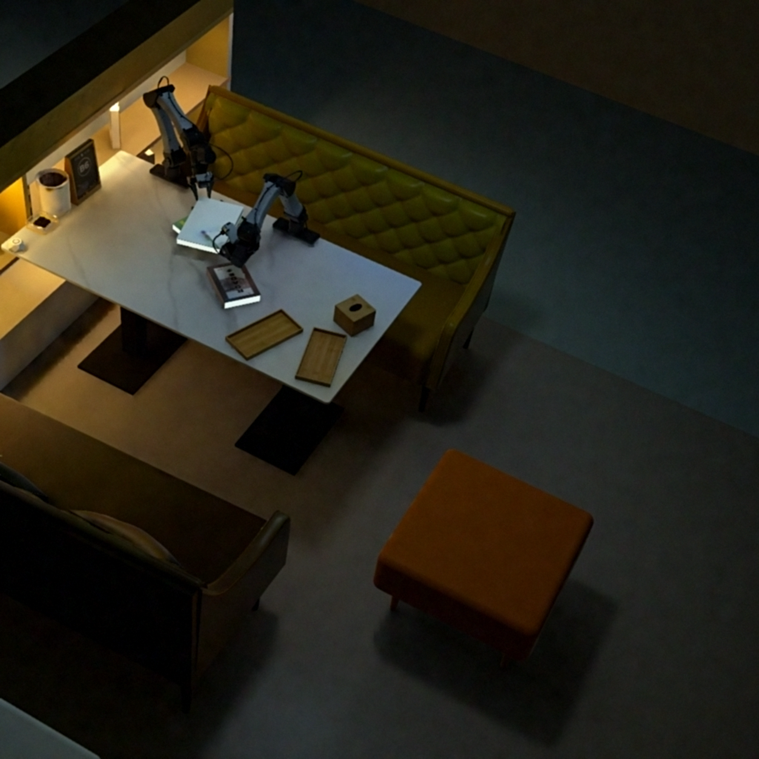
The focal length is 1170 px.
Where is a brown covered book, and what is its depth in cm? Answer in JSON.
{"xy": [233, 294], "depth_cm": 456.7}
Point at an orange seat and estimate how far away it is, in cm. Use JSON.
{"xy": [442, 562], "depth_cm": 423.4}
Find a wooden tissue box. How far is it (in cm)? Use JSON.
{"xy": [353, 323], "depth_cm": 448.6}
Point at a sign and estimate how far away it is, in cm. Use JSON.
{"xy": [79, 190], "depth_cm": 484.6}
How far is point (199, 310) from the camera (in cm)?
453.4
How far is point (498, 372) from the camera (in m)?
5.565
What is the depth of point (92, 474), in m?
4.308
